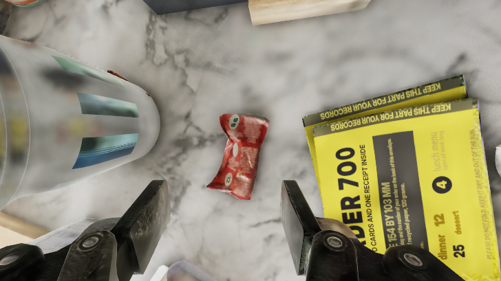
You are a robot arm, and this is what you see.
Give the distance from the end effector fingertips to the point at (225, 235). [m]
0.083

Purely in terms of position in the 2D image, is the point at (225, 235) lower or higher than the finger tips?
Lower.

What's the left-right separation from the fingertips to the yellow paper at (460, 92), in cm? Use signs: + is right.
+15.1

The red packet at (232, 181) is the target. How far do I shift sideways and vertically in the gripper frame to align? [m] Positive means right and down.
(+0.002, +0.017)

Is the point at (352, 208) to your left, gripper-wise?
Nope.

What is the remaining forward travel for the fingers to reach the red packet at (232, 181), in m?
0.041

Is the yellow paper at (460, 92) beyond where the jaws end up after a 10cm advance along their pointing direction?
Nope.

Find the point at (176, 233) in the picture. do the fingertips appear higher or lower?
Higher.

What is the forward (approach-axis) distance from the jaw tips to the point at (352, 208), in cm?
3.3

